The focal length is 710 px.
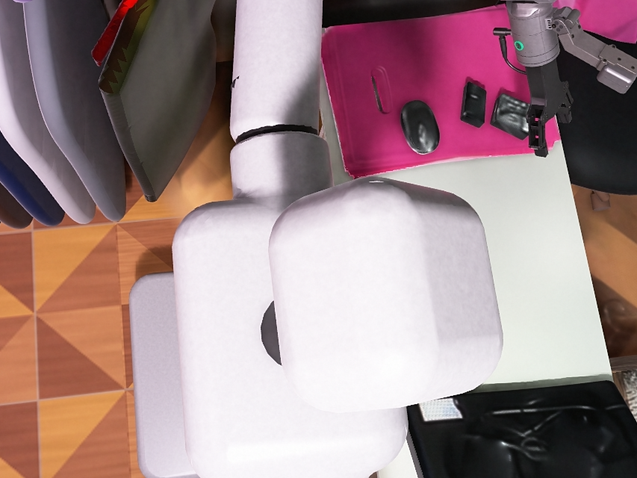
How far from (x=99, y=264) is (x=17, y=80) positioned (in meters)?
0.882

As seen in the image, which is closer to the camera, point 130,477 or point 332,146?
point 332,146

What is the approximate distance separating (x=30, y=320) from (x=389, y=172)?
3.828ft

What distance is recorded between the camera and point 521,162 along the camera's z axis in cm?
123.3

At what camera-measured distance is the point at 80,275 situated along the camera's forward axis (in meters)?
1.923

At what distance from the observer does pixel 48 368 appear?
73.53 inches

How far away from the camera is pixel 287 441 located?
23.28 inches

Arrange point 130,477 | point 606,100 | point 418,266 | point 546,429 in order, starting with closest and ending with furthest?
point 418,266
point 546,429
point 606,100
point 130,477

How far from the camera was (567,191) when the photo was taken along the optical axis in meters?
1.232

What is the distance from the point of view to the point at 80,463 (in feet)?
5.983

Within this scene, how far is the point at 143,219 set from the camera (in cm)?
196.6

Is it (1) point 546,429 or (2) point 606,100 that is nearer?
(1) point 546,429

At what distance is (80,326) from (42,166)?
2.435ft

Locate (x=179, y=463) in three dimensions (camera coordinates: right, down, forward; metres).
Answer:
(-0.309, 0.499, 1.587)

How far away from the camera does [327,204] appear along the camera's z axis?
0.448m

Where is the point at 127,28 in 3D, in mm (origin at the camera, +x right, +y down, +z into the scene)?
(-301, -332, 1125)

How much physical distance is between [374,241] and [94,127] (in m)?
1.067
